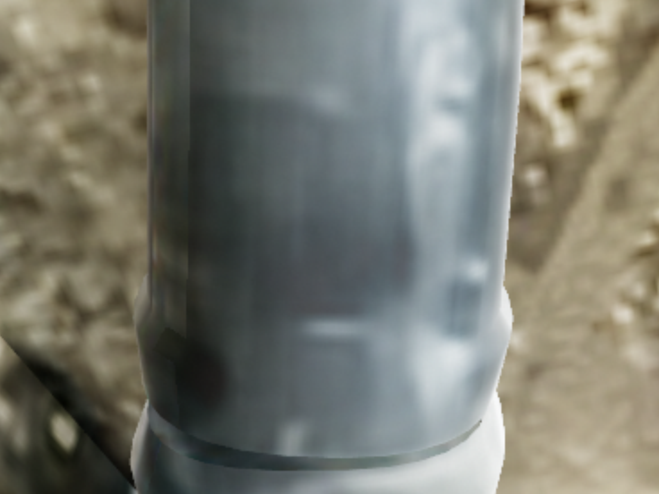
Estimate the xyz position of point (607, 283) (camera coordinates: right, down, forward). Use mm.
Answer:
(56, 7, 228)

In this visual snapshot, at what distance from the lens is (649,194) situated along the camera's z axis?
0.715 ft

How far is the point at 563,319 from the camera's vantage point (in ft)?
0.760

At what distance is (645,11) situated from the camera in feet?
0.655

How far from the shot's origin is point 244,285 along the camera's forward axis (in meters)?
0.159

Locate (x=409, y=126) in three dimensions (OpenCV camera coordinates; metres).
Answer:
(0.011, -0.016, 0.151)

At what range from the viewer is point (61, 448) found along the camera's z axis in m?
0.235

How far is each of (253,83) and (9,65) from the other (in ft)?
0.250

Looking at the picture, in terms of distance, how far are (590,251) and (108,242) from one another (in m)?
0.095

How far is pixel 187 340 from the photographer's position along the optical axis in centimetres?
16.7

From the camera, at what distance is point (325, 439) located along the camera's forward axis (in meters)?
0.168

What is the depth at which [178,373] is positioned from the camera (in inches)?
6.62

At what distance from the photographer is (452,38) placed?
14.8 cm

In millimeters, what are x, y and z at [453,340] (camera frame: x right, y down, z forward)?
(18, 14, 168)
